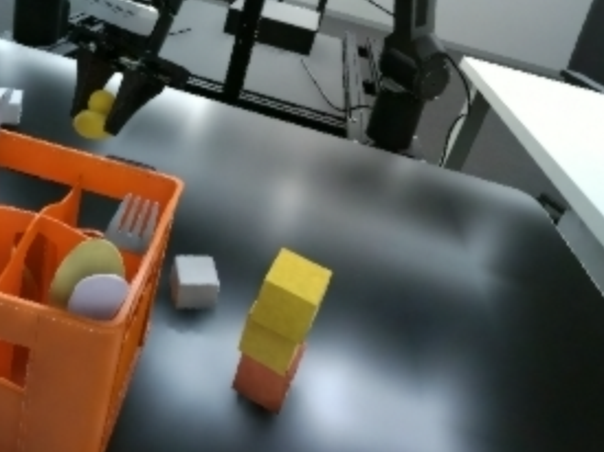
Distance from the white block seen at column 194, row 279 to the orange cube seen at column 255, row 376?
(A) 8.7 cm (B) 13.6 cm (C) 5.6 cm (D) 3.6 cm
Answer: (A) 8.7 cm
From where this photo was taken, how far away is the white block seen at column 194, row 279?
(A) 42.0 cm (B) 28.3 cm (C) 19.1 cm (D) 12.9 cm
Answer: (A) 42.0 cm
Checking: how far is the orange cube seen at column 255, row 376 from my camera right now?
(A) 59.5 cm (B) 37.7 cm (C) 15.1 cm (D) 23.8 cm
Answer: (B) 37.7 cm
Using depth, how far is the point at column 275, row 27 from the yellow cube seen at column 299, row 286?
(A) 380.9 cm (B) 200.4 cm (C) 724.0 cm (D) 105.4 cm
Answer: (D) 105.4 cm
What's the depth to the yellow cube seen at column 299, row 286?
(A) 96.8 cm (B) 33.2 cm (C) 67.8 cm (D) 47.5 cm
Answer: (B) 33.2 cm
